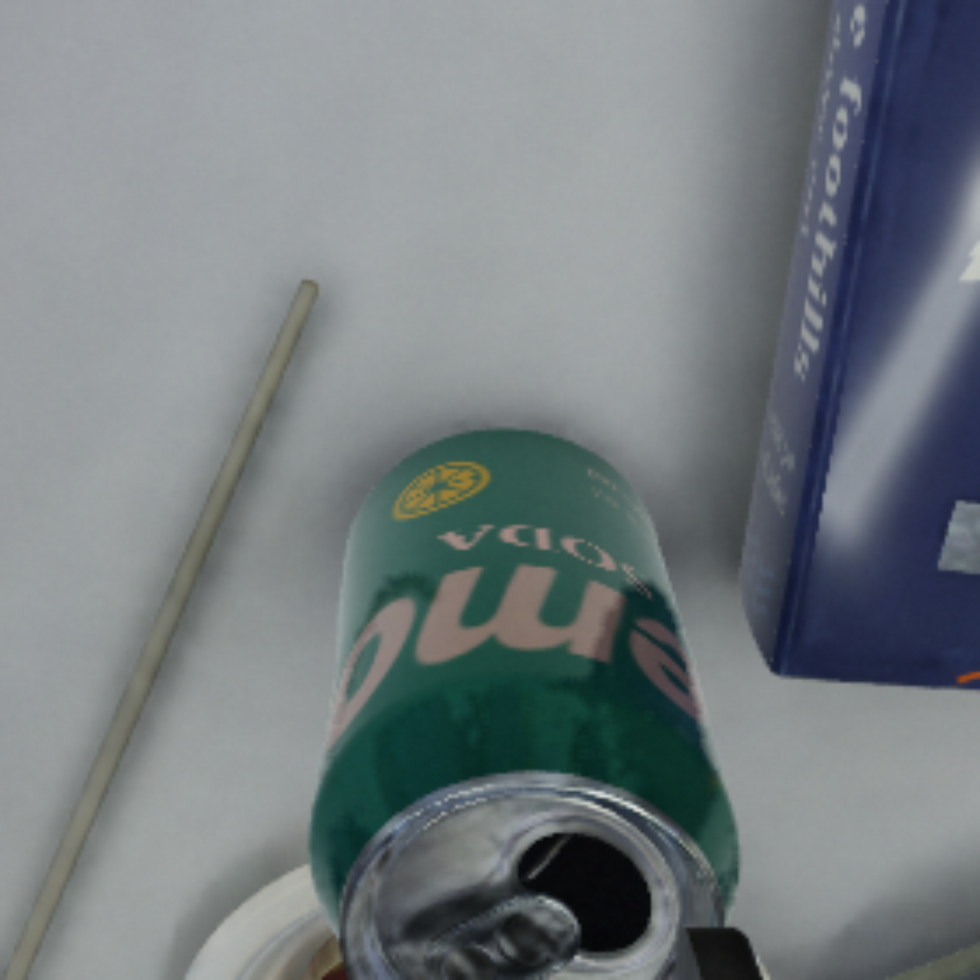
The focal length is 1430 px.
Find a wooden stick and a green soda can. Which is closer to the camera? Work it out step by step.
Wooden stick: pixel (148, 666), depth ≈ 31.7 cm
Green soda can: pixel (544, 645), depth ≈ 20.7 cm
Compare the depths: 20.7 < 31.7
Closer: green soda can
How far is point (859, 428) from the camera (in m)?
0.246
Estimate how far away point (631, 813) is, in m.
0.195
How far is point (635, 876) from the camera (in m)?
0.237
